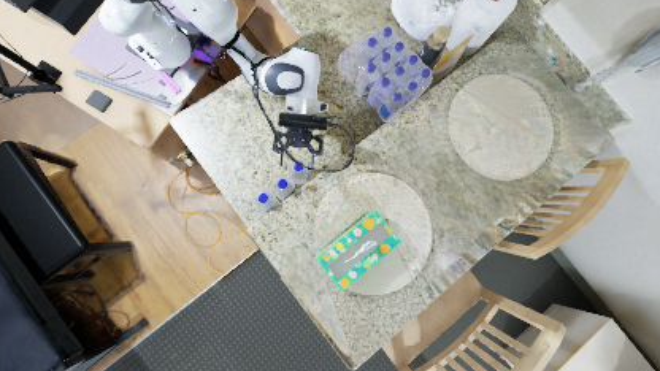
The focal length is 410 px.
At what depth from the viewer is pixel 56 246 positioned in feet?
5.564

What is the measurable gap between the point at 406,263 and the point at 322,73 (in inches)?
28.85

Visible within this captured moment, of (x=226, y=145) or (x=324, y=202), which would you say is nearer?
(x=324, y=202)

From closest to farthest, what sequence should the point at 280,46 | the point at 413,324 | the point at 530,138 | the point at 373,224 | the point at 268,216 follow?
the point at 373,224 < the point at 268,216 < the point at 530,138 < the point at 413,324 < the point at 280,46

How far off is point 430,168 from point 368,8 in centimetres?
67.2

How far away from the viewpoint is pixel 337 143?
1.442 metres

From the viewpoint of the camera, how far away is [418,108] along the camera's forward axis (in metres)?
1.357

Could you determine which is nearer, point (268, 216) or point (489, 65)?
point (268, 216)

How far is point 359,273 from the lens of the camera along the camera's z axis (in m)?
1.179

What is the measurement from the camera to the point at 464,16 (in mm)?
1328

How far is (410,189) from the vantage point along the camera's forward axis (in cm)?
131.3

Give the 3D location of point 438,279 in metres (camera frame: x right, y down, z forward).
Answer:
(0.344, 0.298, 1.288)

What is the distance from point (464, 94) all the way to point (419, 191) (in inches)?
14.67

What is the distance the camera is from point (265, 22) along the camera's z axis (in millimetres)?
1882

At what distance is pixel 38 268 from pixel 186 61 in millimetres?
1028

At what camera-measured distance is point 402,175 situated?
4.343 ft

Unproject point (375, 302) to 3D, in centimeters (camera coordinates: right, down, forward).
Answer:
(14.0, 35.9, 126.6)
